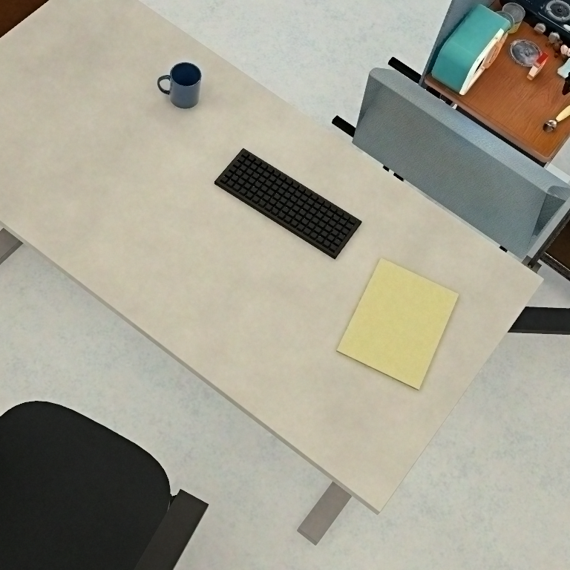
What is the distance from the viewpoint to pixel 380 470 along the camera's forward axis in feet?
6.856

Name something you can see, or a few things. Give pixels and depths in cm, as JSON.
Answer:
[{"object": "silver saucepan lid", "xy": [525, 55], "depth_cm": 274.7}, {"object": "computer keyboard", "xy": [301, 216], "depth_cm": 234.6}, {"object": "mug", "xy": [182, 75], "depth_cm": 245.5}]

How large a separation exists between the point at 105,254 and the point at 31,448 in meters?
0.492

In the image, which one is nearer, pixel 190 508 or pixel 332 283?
pixel 190 508

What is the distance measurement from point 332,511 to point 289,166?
101.0 cm

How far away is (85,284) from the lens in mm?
2199

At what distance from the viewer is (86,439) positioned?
227.7cm

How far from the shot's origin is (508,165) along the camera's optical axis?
2417 millimetres

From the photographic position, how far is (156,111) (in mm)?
2450

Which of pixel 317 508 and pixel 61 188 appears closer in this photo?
pixel 61 188

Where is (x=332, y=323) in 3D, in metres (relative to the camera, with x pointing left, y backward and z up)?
(-0.113, -2.239, -0.090)

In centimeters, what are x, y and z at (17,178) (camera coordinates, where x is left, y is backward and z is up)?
(65.0, -230.4, 25.9)

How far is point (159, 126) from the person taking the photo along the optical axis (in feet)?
7.971

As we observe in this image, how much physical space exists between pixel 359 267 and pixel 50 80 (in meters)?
0.934

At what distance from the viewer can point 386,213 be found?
2401 millimetres

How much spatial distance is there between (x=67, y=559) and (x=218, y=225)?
854mm

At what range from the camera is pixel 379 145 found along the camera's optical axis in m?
2.779

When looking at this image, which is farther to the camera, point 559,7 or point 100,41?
point 559,7
